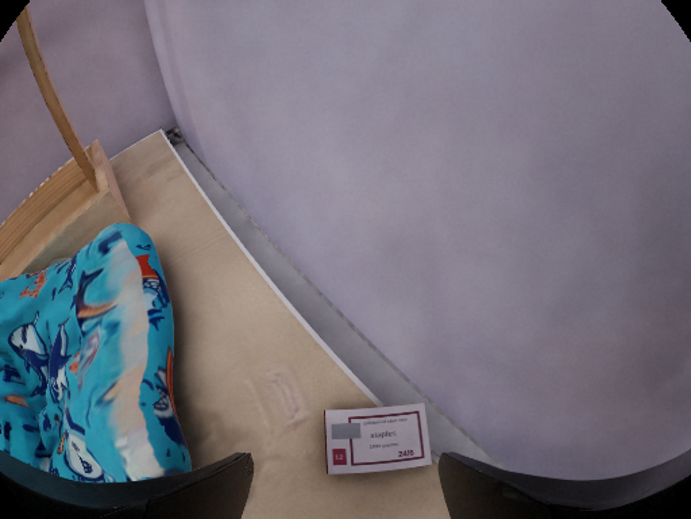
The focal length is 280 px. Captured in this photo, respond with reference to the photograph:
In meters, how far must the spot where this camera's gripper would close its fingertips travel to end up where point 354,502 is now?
0.067

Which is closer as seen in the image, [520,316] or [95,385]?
[520,316]

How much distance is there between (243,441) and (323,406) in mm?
55

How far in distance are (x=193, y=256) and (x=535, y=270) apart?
24.3 cm

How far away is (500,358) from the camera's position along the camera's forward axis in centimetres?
10.4

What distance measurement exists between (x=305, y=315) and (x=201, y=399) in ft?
0.387

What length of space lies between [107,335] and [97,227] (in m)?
0.154

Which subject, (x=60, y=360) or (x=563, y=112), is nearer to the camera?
(x=563, y=112)

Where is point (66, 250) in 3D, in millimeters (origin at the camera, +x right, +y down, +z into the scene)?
(-283, -9, 185)

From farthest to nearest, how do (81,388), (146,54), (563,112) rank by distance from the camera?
(146,54) → (81,388) → (563,112)

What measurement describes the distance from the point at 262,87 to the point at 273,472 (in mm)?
219

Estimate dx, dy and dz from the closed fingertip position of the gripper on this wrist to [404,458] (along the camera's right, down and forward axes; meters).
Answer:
(0.030, 0.031, 0.032)

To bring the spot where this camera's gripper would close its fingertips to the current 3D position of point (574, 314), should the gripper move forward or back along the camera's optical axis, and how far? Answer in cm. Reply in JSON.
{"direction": "back", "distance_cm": 2.5}

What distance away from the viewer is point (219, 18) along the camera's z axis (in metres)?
0.119

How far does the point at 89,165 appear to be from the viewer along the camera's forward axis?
0.227m

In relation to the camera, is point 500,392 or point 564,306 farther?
point 500,392

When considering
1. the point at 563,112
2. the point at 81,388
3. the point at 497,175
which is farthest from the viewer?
the point at 81,388

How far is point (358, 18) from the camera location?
6.5cm

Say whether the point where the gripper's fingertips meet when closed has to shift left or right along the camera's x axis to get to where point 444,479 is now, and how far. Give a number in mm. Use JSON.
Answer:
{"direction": "right", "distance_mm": 39}

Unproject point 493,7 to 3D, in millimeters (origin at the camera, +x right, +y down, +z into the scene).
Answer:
(32, -55, 37)

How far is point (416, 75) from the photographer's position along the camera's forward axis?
65 millimetres

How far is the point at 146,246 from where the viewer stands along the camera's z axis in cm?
18.3

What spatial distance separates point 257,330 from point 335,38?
0.174 metres

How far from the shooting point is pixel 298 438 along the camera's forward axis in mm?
140

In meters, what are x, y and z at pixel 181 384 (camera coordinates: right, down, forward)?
(-0.112, 0.085, 0.156)

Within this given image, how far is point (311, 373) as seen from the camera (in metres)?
0.165

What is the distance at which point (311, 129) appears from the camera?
0.121 meters
